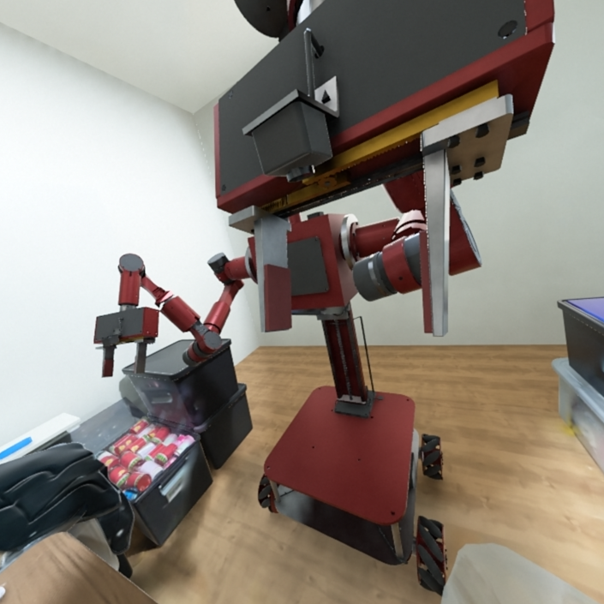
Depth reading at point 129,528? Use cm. approximately 74.4 cm
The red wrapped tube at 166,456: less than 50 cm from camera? no
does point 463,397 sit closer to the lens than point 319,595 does no
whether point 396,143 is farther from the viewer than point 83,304 no
